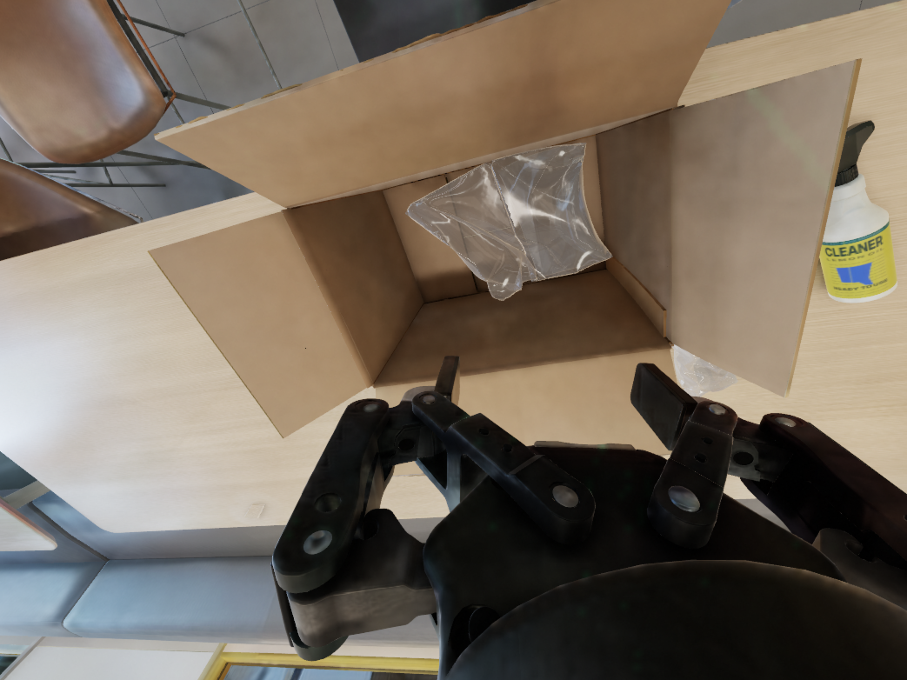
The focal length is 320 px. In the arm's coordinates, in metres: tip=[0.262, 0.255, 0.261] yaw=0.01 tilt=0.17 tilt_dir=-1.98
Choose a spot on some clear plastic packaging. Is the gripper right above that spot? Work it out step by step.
Clear plastic packaging: pixel (525, 211)
Spot straight below the gripper: (524, 236)
Gap right in the picture ≈ -0.002 m
Gap up in the picture ≈ 0.033 m
Picture right, in the arm's axes = (cos(yaw), sin(yaw)) = (cos(0.01), sin(0.01)) = (1.000, 0.010)
Picture up, in the arm's axes = (-sin(yaw), cos(yaw)) = (-0.010, 1.000)
Move = gap right × picture right + gap up × picture up = -0.002 × (1.000, 0.010) + 0.033 × (-0.010, 1.000) = (-0.002, 0.033) m
Goal = tip + move = (0.262, 0.255) + (-0.002, 0.033) = (0.260, 0.288) m
Length of the move = √((-0.002)² + 0.033²) = 0.033 m
Lined up (within 0.02 m)? 0.033 ≥ 0.02, so no
